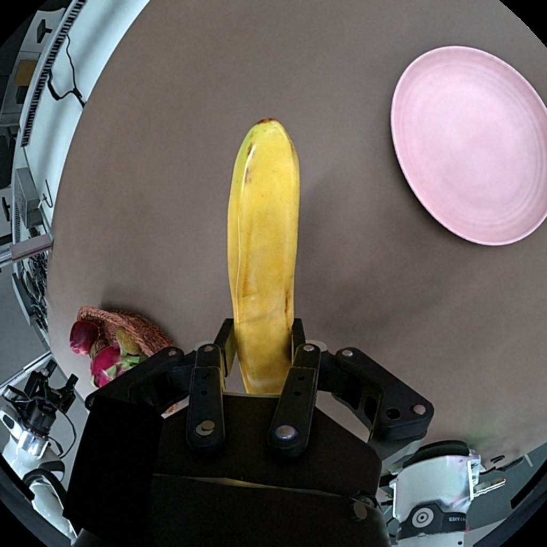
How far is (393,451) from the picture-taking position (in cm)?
6.0

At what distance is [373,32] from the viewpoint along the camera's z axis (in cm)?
15.2

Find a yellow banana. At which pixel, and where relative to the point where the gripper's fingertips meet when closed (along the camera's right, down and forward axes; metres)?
(265, 306), offset (0.001, -0.022, -0.027)

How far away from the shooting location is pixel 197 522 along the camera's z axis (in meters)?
0.021

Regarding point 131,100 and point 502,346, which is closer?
point 502,346

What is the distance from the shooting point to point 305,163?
23.4 cm

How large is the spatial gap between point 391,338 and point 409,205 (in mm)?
156

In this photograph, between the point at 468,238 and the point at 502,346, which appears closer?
the point at 468,238

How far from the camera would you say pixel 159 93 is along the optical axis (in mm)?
258

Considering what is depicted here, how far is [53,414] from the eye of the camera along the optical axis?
31.5cm

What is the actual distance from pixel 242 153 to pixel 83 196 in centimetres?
49.9

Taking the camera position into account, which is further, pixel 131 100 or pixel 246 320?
pixel 131 100

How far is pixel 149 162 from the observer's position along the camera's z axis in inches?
11.91

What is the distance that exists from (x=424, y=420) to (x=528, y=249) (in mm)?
268

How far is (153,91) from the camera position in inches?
10.25

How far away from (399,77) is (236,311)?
0.866 feet

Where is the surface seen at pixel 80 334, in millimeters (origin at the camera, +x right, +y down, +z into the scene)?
(-420, 133, 404)

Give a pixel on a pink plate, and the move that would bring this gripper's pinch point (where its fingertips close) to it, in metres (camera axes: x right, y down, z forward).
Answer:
(499, 146), offset (0.233, -0.169, -0.017)

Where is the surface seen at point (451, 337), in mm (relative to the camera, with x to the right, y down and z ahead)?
(215, 78, 234)
